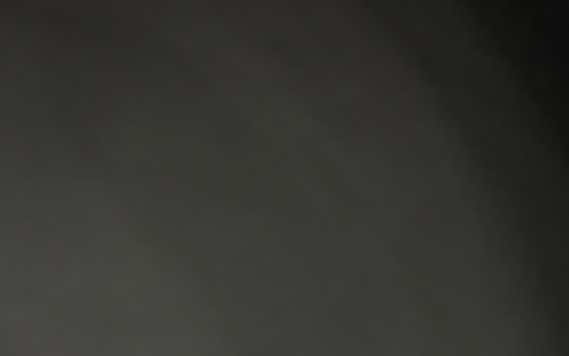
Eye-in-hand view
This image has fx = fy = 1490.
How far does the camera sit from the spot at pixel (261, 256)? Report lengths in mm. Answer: Somewhere near 235 mm.
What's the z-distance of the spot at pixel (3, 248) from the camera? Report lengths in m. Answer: 0.240 m.
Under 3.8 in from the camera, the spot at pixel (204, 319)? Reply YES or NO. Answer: NO
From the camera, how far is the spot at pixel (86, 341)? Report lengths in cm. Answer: It's 24.1 cm away.
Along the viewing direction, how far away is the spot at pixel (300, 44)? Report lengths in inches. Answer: That's 9.0 in.
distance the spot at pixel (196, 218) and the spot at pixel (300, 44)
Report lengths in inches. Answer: Around 1.3 in.
